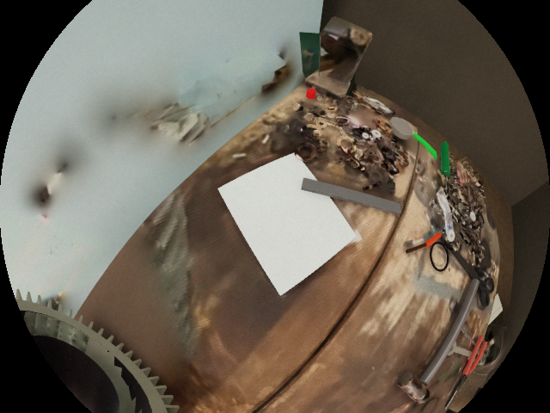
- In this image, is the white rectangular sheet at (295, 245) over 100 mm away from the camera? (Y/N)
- Y
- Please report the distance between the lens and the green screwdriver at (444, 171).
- 297 mm
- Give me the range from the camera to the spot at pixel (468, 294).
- 204 mm
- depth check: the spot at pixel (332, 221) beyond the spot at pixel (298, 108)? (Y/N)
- N
